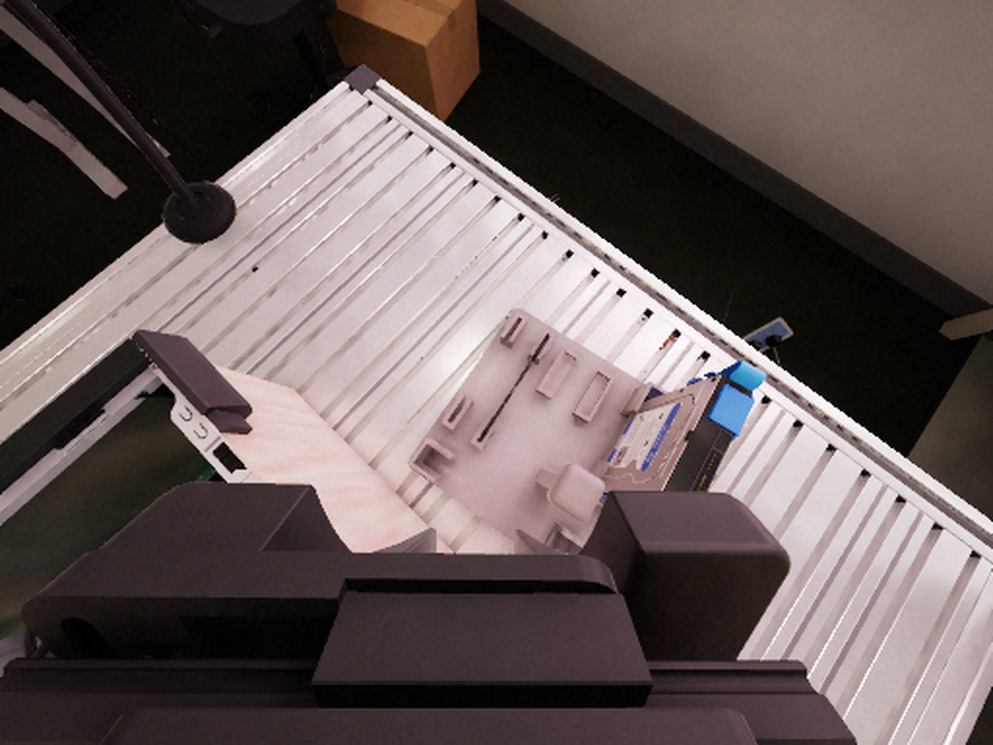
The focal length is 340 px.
(1) Is point 447,321 on the left or right of the gripper as seen in the photo?
Solution: Left
(2) Measure the sideways offset of point 396,462 from the jaws. Round it.
Solution: 9 centimetres left
(3) does the gripper need to shift left to line up with point 516,410
Solution: No
(4) Forward distance along the tool axis, fingertips to point 447,321? Round it.
Solution: 28 centimetres
(5) How much reach is still needed along the approach axis to get level with point 396,462? Round it.
Solution: 19 centimetres
(6) How far does point 516,410 lie from the point of view of this shot? Round it.
Solution: 37 centimetres
